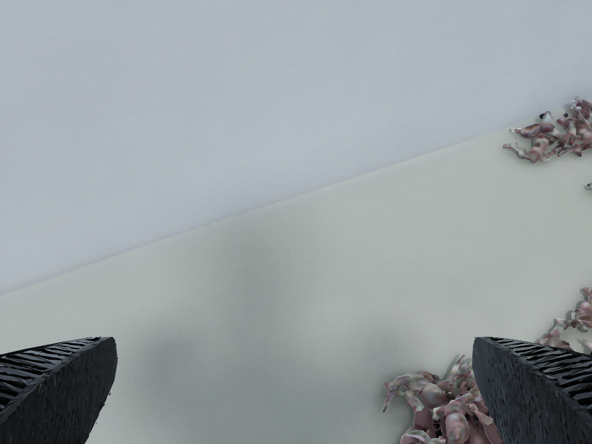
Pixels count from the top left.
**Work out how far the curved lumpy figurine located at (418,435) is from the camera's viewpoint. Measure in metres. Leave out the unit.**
0.346

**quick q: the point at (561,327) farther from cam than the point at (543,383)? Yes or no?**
Yes

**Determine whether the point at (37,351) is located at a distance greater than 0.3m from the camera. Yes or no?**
No

